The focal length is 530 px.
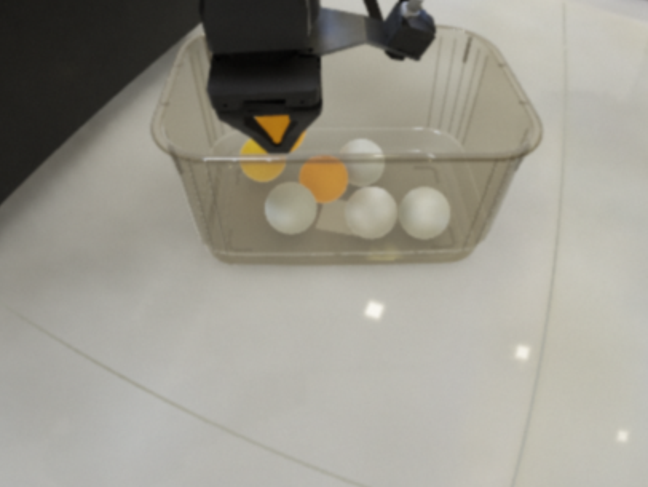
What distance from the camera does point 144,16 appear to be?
497mm

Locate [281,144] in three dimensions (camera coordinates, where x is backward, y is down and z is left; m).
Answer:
(-0.375, -0.071, 0.030)

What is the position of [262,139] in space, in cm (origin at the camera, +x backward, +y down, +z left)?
(-36.7, -7.3, 4.3)

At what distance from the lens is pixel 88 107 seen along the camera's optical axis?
0.46m

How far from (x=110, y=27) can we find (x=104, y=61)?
34mm

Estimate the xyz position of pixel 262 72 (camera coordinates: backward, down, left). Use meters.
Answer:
(-0.295, -0.099, 0.035)

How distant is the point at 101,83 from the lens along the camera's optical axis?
18.44 inches

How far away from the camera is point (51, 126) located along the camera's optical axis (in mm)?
421

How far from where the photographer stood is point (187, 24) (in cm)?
58.1

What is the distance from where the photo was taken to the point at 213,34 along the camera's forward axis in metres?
0.26

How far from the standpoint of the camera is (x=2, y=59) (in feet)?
1.12

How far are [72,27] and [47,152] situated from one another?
115 millimetres

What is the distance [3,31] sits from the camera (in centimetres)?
33.1

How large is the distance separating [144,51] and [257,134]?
0.825 ft

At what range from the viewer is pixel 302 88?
0.947ft

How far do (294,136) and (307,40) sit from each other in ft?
0.32

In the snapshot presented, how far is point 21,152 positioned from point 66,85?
76 millimetres
